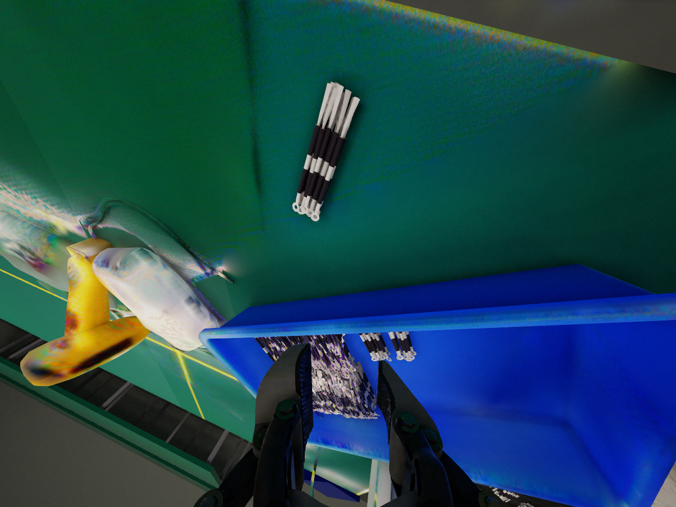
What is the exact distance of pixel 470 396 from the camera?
29.0cm

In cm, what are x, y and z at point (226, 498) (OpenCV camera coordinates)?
(-3.7, 8.3, 6.9)

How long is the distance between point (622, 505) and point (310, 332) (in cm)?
35.6

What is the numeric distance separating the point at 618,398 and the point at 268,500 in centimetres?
28.4

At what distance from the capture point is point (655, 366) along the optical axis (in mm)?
136

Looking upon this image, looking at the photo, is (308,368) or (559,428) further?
(559,428)

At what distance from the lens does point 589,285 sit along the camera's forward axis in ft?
0.464

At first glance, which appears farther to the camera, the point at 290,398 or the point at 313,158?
the point at 313,158

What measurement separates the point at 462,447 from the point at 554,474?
92 mm

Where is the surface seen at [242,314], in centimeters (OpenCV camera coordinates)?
(-14.3, 9.1, 30.7)

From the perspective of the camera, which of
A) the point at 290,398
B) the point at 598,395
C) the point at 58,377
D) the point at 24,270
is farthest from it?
the point at 24,270

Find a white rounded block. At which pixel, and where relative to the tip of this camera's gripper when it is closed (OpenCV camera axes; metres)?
(137, 277), offset (-0.296, -0.042, 0.156)

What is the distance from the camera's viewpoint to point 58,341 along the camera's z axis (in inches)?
12.97

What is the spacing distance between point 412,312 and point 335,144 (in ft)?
0.507

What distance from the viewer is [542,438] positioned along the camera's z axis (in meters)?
0.259

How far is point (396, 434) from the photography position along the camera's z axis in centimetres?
8.7

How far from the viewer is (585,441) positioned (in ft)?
0.769

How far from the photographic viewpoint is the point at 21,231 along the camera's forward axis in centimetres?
39.6
